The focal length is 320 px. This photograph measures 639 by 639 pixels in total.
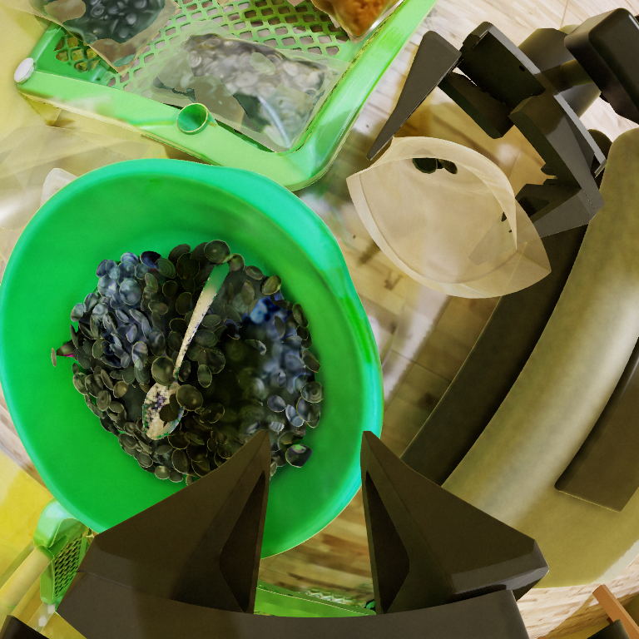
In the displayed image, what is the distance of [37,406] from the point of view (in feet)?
0.76

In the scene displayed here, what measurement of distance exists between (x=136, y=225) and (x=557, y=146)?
0.33 m

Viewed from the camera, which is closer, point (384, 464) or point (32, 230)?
point (384, 464)

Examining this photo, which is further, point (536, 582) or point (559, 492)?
point (559, 492)

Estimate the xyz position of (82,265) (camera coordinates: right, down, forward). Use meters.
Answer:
(-0.245, -0.056, 0.269)

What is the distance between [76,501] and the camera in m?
0.21

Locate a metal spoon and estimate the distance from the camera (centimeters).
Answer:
(151,428), 25.7 centimeters

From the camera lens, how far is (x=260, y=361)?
0.29 metres

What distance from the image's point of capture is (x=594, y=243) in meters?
0.19

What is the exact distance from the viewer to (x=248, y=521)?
0.282 ft

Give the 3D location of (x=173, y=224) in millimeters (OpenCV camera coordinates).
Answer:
(-140, -92, 280)

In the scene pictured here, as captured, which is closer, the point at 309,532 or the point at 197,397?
the point at 309,532

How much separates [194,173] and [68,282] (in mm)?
214

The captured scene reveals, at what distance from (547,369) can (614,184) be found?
6.82 inches

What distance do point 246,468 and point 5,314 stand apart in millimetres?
283

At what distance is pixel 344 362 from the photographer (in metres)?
0.23

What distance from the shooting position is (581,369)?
0.17 m

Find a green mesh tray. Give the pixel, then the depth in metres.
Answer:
(334, 114), 0.237 metres

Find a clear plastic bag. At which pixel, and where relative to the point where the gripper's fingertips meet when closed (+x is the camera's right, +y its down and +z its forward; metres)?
(431, 215), offset (0.072, -0.110, 0.076)

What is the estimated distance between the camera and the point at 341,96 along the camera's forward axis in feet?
0.77
